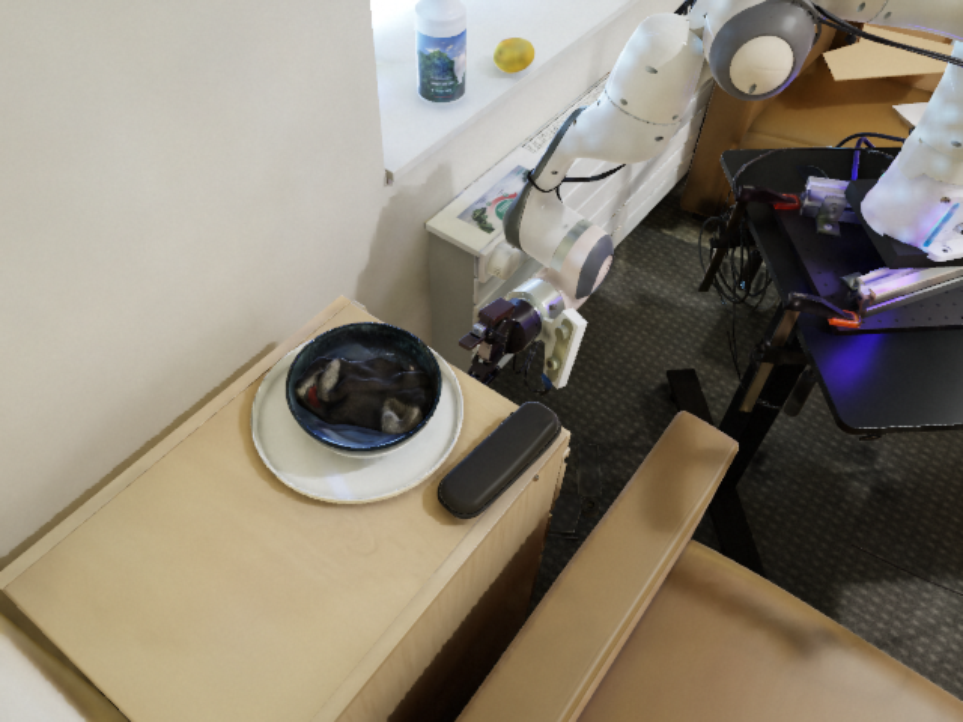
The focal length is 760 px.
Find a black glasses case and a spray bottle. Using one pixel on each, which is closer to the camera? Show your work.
Black glasses case: pixel (516, 432), depth ≈ 91.6 cm
Spray bottle: pixel (440, 39), depth ≈ 124.3 cm
Compare the depths: 91.6 < 124.3
Closer: black glasses case
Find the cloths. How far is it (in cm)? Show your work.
Location: (378, 397)
Edge pixels: (296, 381), (430, 403)
Span in pixels = sqrt((430 - 296)^2 + (403 - 381)^2) = 136 px
True span ≈ 16.2 cm
Depth = focal length * true span / span in pixels = 760 * 16.2 / 136 = 90.5 cm
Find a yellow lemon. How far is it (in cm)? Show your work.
Location: (516, 57)
Edge pixels: (493, 54), (534, 54)
Span in pixels = 534 - 493 = 41 px
True span ≈ 7.4 cm
Depth = focal length * true span / span in pixels = 760 * 7.4 / 41 = 137.2 cm
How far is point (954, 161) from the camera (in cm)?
99.3
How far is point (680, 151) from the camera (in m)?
2.07
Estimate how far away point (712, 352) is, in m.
2.04
